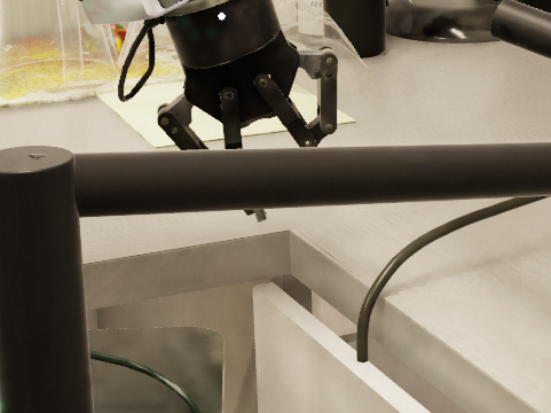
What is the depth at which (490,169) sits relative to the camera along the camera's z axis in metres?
0.644

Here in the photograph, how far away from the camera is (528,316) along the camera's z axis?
115.9 centimetres

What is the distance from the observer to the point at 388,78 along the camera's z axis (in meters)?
1.852

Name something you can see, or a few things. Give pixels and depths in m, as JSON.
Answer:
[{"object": "black power cable", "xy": [370, 301], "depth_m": 1.197}]

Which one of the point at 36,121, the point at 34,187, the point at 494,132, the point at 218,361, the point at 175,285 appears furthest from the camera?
the point at 36,121

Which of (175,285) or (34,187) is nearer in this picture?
(34,187)

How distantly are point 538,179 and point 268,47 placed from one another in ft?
1.668

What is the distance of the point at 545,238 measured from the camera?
4.317 ft

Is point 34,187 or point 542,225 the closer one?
point 34,187

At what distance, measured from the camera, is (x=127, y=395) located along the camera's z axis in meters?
1.010

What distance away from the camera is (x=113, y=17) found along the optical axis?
3.543 ft

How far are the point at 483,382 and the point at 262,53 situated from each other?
0.891ft

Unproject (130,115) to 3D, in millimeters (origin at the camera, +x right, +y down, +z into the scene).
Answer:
(-150, -94, 1728)

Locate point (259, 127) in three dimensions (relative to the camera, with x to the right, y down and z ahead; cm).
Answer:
(-1.6, -7.8, 166.0)

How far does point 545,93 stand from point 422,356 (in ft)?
2.200

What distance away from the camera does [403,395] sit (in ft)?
3.748

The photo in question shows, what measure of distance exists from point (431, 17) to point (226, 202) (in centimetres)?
147.5

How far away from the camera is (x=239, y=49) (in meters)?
1.118
